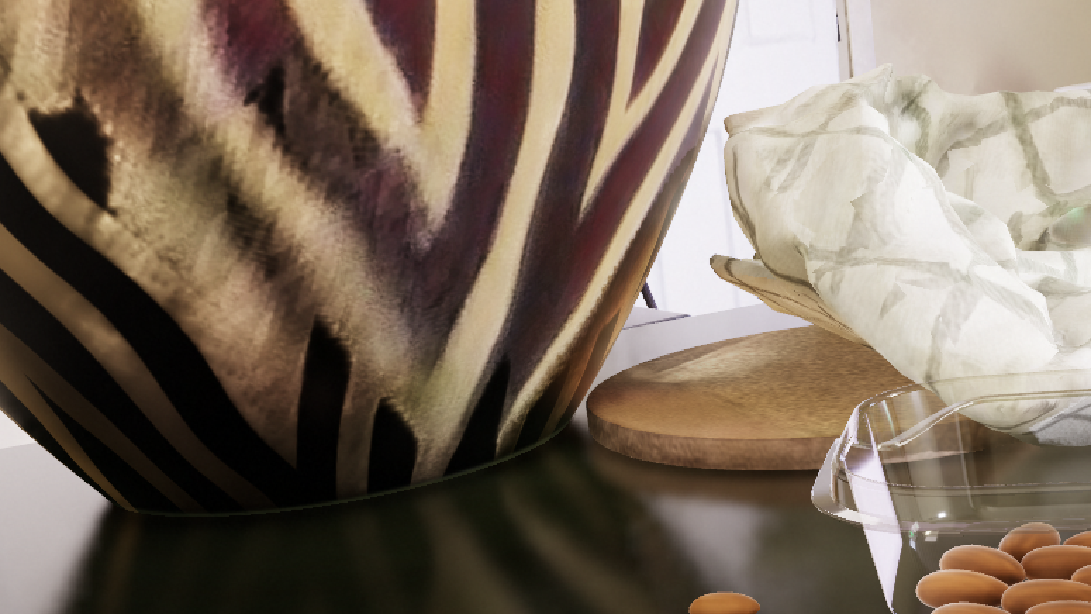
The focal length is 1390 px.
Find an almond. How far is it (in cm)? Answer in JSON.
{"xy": [710, 613], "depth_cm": 27.7}
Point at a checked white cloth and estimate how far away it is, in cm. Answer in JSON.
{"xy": [1039, 259], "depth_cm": 42.2}
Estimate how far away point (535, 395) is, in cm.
42.2
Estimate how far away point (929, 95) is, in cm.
46.1
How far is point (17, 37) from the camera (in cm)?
31.0
